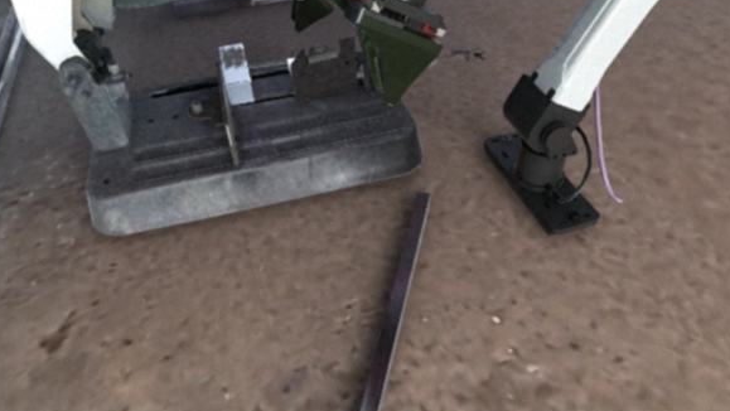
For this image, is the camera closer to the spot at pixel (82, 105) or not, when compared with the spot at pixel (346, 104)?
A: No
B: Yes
B

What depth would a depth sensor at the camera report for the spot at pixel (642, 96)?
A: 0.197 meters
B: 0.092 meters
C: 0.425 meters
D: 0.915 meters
D

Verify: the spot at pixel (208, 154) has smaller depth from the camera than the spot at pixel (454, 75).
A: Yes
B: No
A

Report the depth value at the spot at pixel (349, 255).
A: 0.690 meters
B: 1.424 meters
A

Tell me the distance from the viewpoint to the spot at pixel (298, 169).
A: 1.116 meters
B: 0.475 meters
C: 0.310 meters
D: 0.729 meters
D

